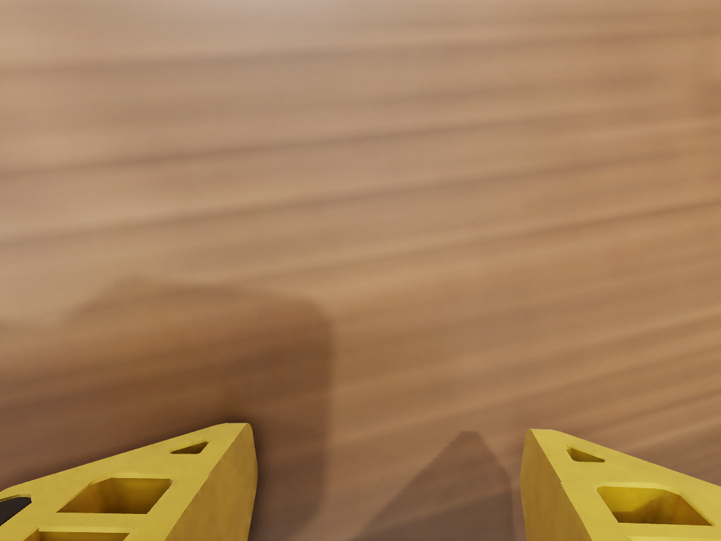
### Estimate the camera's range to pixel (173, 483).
0.072 m

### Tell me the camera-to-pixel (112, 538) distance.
0.062 m

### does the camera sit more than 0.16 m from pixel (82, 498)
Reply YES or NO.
NO

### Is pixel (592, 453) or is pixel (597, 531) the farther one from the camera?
pixel (592, 453)

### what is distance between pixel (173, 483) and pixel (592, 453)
0.060 m

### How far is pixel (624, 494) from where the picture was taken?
0.071 m

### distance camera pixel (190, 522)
0.067 m

